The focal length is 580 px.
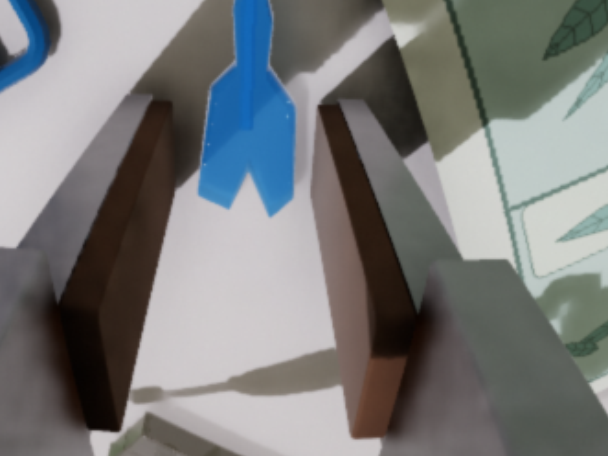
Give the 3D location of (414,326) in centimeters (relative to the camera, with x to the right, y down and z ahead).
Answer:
(0.8, 0.7, 4.3)

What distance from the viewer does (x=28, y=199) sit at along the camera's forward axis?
0.282ft

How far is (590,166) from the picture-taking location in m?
0.08

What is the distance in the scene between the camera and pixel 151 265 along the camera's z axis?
65mm

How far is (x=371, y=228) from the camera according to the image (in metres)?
0.05

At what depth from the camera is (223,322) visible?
0.10m

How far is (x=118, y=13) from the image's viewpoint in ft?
0.24

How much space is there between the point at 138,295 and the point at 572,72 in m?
0.07

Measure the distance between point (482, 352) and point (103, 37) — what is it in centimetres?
6.5

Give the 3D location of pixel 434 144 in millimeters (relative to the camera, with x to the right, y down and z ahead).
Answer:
(18, -11, 80)

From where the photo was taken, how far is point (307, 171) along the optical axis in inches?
3.44

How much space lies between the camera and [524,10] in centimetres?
7.0

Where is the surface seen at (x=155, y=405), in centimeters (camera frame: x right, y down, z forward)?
(-3.0, 3.7, 11.3)

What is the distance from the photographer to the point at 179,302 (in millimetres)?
99

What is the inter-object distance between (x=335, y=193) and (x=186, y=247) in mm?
37
